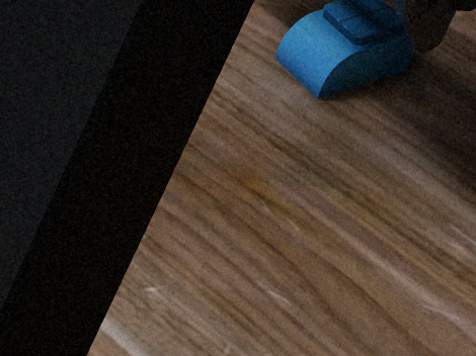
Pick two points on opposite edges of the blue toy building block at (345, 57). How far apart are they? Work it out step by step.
Actual size ≈ 3.7 cm
Endpoints: (328, 4), (355, 86)
Size in the image = √((355 - 328)² + (86 - 4)²) = 86 px
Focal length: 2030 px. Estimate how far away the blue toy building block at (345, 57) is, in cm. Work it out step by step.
Depth = focal length × actual size / size in the image = 2030 × 3.7 / 86 = 87.3 cm
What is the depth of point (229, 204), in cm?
77.8
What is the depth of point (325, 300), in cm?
74.3
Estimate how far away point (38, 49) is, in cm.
38.8
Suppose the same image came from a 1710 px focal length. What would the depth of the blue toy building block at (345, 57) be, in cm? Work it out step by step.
Depth = focal length × actual size / size in the image = 1710 × 3.7 / 86 = 73.6 cm
